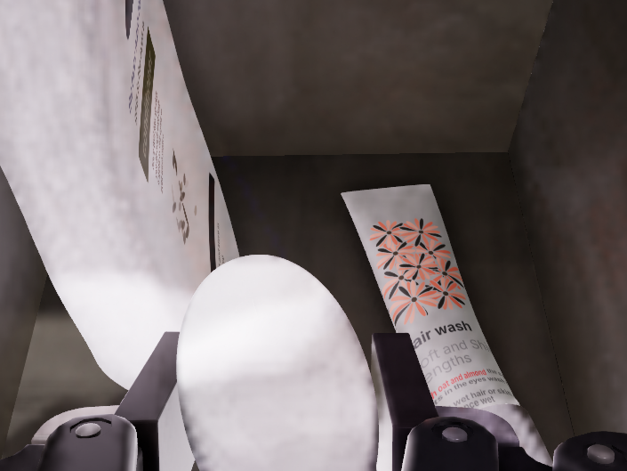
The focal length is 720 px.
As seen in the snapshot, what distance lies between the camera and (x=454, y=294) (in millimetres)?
242

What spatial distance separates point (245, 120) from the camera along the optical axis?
292mm

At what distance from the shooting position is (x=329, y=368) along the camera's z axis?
0.113 metres

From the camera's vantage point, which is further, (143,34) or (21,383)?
(21,383)

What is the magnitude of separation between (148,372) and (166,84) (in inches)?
4.67

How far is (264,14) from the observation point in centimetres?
25.1

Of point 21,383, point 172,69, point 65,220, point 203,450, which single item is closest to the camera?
point 203,450

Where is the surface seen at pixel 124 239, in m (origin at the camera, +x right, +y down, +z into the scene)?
(-0.039, 0.001, 0.149)

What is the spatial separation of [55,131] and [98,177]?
13mm

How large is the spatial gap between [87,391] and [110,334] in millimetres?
82

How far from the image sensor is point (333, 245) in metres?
0.280

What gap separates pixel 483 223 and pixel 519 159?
0.102ft

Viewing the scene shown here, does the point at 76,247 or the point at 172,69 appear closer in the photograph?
the point at 76,247

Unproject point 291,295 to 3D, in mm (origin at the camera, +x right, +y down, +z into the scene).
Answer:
(-4, 10, 121)

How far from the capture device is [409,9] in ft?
0.820

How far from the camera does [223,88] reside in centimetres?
27.8

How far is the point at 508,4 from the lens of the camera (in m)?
0.249

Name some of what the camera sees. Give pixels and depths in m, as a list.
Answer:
- white container (282, 419): 0.108 m
